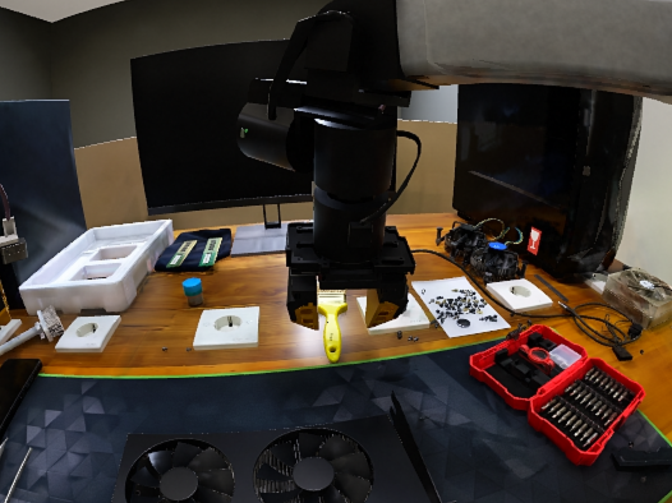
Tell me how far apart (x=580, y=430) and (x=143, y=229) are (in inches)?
34.57

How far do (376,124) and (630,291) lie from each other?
1.713ft

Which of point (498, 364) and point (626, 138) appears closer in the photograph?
point (498, 364)

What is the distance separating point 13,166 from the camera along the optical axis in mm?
449

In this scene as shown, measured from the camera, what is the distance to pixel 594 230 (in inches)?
20.41

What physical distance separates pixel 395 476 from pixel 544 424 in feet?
0.523

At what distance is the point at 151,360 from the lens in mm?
388

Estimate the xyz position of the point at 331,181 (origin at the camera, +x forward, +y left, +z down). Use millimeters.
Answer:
(235, 3, -47)

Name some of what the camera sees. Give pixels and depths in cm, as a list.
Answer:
- white packaging tray (111,291): 47.2 cm
- graphics card (385,467): 22.3 cm
- white socket plate (523,301): 49.0 cm
- white paper sheet (436,287): 55.8 cm
- red screwdriver bit case (556,416): 28.0 cm
- clear fan (654,309): 38.6 cm

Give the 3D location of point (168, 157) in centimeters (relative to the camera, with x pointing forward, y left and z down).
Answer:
(66.2, 34.8, -19.7)

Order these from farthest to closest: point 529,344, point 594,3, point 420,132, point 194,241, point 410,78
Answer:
point 420,132
point 194,241
point 529,344
point 410,78
point 594,3

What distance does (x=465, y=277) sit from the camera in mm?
596

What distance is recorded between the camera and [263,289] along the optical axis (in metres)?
0.566

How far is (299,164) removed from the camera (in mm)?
265

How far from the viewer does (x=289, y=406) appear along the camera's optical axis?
12.87 inches

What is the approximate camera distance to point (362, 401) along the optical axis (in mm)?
333

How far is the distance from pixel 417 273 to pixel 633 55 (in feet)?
1.720

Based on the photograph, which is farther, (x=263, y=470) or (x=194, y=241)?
(x=194, y=241)
